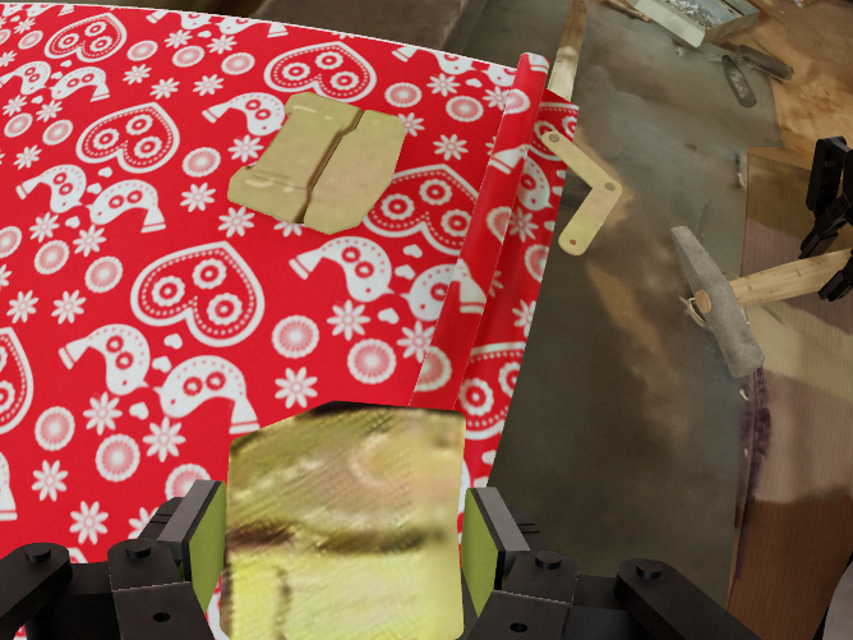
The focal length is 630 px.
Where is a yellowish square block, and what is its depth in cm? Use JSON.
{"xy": [303, 509], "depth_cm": 15.1}
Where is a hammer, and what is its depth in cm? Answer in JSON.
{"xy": [768, 288], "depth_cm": 38.7}
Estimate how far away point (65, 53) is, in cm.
35.8
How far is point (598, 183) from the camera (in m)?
0.286
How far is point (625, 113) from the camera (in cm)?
49.3
